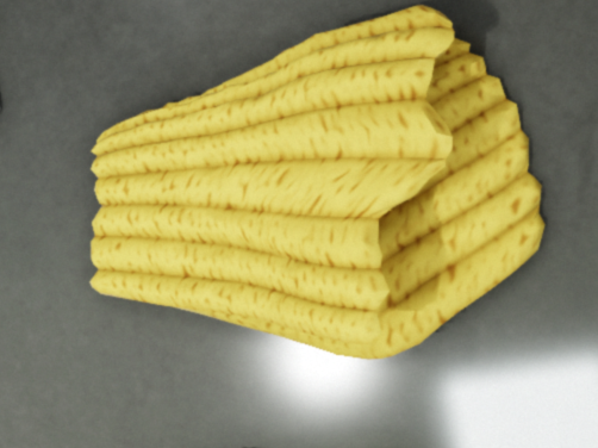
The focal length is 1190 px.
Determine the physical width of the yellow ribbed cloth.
approx. 8.2 inches

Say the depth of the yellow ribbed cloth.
approx. 20.6 inches

